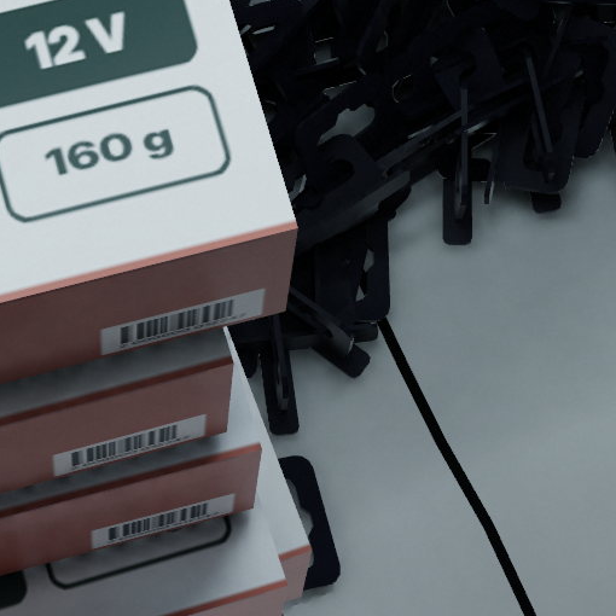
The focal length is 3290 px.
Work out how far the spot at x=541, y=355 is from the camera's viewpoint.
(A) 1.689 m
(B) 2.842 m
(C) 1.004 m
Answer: (C) 1.004 m
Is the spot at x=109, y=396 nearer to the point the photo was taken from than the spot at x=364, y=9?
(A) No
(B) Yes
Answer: (B) Yes
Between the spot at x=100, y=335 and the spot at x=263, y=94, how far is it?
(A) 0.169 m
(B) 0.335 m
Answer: (B) 0.335 m
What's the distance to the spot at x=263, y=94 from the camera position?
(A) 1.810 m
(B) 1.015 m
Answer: (B) 1.015 m
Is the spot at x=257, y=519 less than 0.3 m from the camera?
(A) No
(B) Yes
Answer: (A) No
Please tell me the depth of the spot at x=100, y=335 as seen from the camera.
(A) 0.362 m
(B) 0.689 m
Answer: (B) 0.689 m
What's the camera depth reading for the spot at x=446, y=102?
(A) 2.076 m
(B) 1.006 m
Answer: (B) 1.006 m
